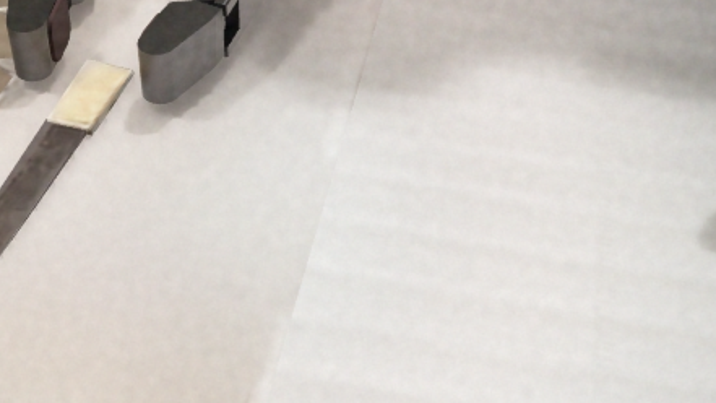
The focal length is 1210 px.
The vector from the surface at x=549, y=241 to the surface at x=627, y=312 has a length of 2.1 inches.
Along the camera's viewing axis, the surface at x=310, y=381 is 19.9 inches out.
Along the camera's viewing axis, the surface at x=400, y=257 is 22.4 inches out.
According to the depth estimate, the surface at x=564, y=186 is 24.4 inches from the camera.
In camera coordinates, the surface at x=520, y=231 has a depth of 23.2 inches.
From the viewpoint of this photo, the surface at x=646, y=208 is 24.0 inches away.
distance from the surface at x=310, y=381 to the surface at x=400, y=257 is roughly 3.5 inches
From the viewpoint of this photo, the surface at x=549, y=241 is 23.0 inches away.
